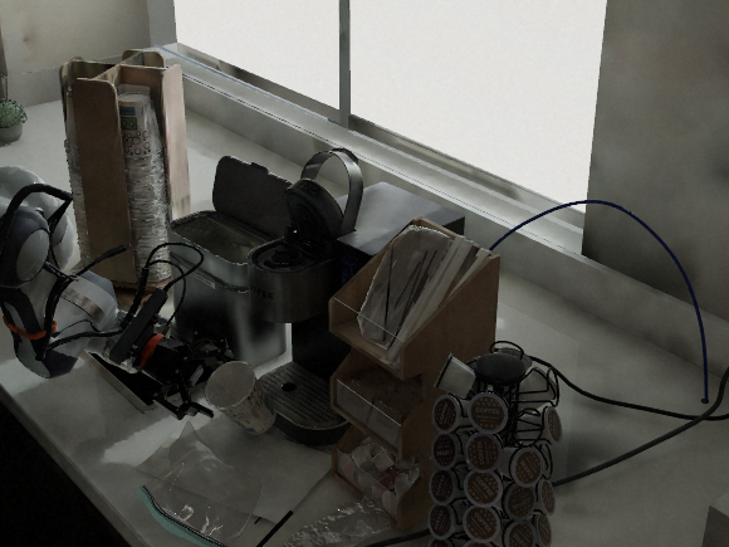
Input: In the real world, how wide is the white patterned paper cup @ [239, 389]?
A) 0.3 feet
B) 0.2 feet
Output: A) 0.3 feet
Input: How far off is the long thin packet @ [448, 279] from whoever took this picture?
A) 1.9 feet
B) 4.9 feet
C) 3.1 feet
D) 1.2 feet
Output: B) 4.9 feet
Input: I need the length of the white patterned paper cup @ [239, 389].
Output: 0.4 feet
